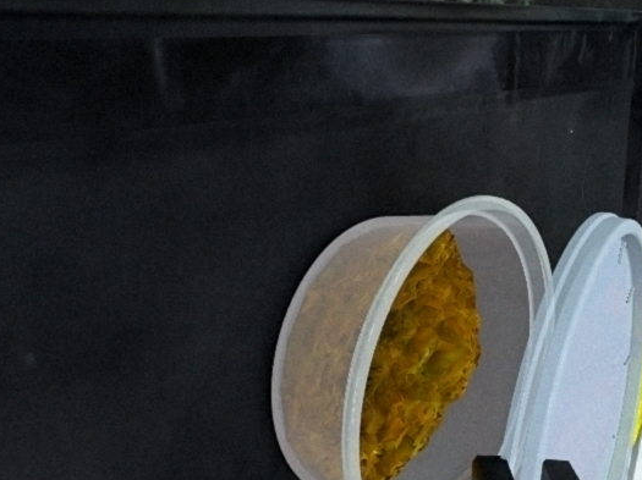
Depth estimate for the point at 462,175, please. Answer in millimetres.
about 288 millimetres

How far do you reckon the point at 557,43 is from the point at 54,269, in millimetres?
about 246 millimetres

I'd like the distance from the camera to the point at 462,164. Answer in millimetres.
about 287 millimetres

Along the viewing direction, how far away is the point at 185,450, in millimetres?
about 203 millimetres

